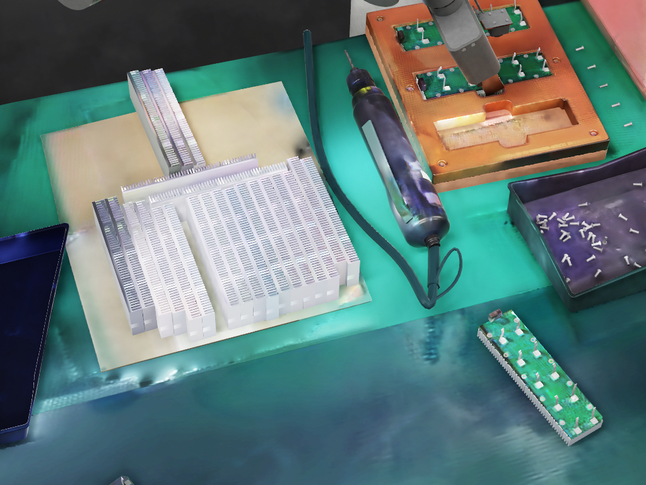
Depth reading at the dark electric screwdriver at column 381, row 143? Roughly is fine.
around 1.7 m
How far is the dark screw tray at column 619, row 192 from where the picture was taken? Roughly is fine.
around 1.7 m
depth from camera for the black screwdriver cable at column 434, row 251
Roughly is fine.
around 1.6 m
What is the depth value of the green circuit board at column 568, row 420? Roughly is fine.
around 1.5 m
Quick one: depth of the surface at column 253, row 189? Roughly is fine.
around 1.7 m
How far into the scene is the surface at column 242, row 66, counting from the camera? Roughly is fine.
around 1.9 m
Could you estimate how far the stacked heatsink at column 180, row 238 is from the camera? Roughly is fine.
around 1.6 m
